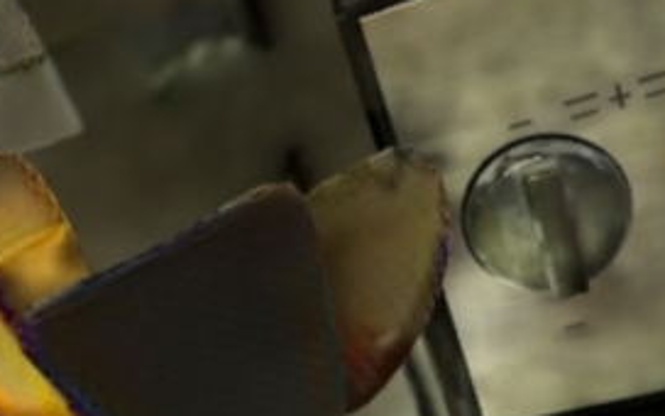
Distance from the black spatula located at (211, 378) to the surface at (226, 285) (centimetres)? Format: JSON -> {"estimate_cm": 3.3}
Say how far the surface at (84, 62) is from the surface at (103, 407). Give it in centimetres. Format: JSON -> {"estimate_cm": 20.4}
Tell me the distance from the camera to the surface at (84, 62). Give it in centimetres. Format: JSON -> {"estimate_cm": 42.8}
From the surface at (218, 282), how far is the surface at (375, 84) (centimetres)? Format: JSON -> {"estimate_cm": 10.3}
Tell me if the black spatula located at (211, 378) is nearer to the camera than 60 cm. Format: JSON -> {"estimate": true}
Which is farther out, the surface at (218, 282) or the surface at (375, 84)? Format: JSON -> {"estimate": "surface at (375, 84)"}
